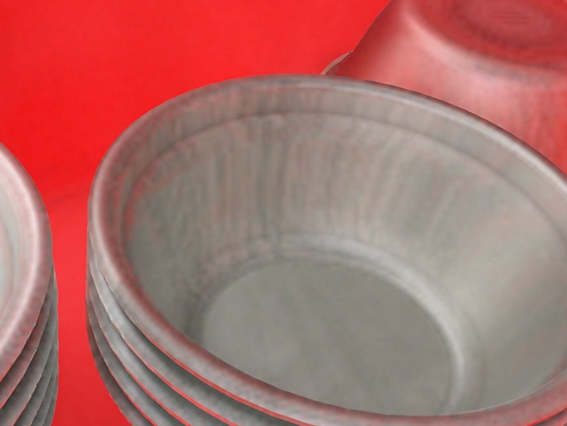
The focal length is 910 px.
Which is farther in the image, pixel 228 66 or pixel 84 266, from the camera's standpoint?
pixel 228 66

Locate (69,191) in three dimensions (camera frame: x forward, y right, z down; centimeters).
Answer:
(37.3, -8.8, -0.9)

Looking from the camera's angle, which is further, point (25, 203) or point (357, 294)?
point (357, 294)

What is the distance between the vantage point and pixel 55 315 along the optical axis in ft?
0.710

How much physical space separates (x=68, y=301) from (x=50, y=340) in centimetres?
12.4

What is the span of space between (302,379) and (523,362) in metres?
0.064

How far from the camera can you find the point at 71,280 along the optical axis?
1.115 ft

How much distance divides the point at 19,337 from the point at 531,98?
0.232 meters

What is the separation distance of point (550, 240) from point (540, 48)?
11.9cm

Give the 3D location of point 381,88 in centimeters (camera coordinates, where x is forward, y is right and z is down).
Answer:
(30.3, 3.2, -4.1)

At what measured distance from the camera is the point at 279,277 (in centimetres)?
30.3

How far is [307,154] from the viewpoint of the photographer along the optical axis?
0.308m

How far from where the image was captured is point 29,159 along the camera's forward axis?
359mm

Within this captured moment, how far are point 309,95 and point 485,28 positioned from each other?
0.107 metres

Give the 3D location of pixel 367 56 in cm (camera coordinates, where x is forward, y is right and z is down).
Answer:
(38.5, 3.6, -6.6)

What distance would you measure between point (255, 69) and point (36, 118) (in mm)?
109

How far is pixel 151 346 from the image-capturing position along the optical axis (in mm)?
212

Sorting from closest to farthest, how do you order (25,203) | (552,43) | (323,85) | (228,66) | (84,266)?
(25,203) < (323,85) < (84,266) < (552,43) < (228,66)

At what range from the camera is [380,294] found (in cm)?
30.4

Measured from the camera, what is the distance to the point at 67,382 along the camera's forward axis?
0.995 ft

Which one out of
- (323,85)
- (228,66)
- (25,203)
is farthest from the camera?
(228,66)

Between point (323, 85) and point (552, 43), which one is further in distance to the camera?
point (552, 43)

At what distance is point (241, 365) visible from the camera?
270mm
